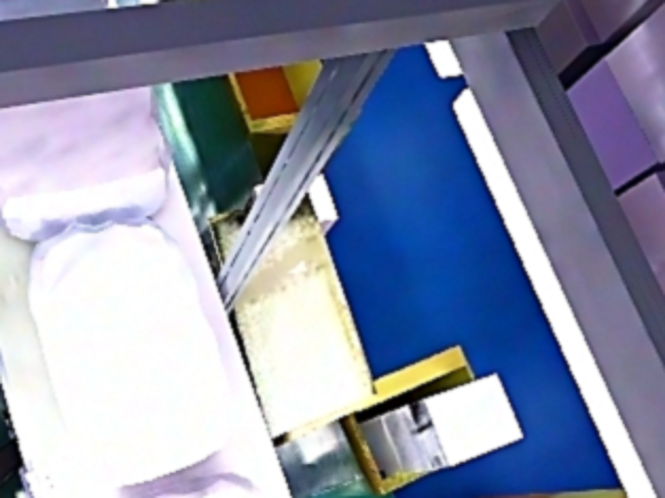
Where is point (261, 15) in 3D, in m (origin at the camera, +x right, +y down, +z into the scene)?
(-0.056, -0.171, 0.517)

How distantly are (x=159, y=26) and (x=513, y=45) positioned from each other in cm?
33.7

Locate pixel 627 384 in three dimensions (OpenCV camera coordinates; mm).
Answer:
(262, 126, 606)

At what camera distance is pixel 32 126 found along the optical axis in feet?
3.314

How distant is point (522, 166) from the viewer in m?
0.670

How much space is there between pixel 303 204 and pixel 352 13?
0.919 meters

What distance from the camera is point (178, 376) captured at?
948 mm

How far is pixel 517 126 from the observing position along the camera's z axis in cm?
66.5

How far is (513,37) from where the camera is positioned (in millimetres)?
660

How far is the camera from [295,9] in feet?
1.741

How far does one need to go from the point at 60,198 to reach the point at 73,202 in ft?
0.065

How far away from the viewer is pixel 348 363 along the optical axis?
1.390 meters

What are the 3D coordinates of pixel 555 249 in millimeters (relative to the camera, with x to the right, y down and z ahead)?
(208, 5, 651)

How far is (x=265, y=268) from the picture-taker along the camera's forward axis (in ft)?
4.510

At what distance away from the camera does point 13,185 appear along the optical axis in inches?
38.85

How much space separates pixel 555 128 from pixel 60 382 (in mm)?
730
